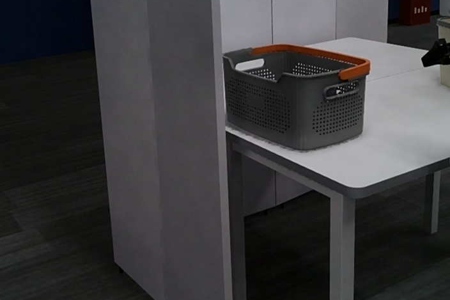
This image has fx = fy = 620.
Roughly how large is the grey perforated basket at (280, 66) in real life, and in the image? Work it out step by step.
Physical size ≈ 37.5 cm
Opposite edges: (224, 88), (364, 105)
Size in pixels = √((364 − 224)² + (105 − 88)²) = 141 px
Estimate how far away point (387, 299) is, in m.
2.157
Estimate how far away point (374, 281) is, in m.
2.265
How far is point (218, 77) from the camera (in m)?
1.567
